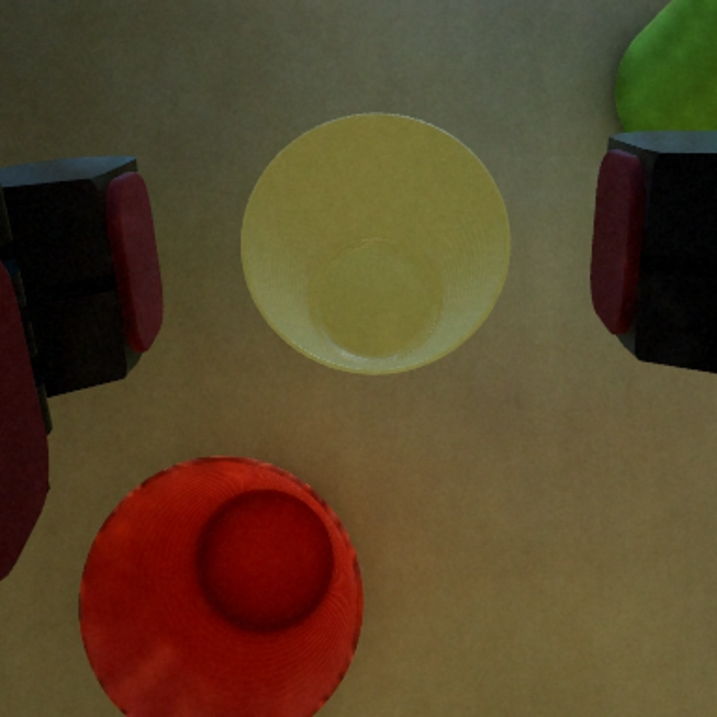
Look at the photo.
1. How wide should I open the fingers to get around the yellow plastic cup @ 372,223? Report lengths in cm. No need to be exact. Use a full sentence.
The span of the yellow plastic cup @ 372,223 from edge to edge is 8 centimeters.
2. Guess how far the red-orange plastic cup @ 281,624 is from the lens. Report lengths in cm. No need to be exact. Use a full sentence.
The z-distance from the camera to the red-orange plastic cup @ 281,624 is 27 centimeters.
3. Estimate the camera's range to the yellow plastic cup @ 372,223. Report lengths in cm. No need to be exact. Use a full sentence.
Measured from the camera, the yellow plastic cup @ 372,223 is 27 centimeters away.
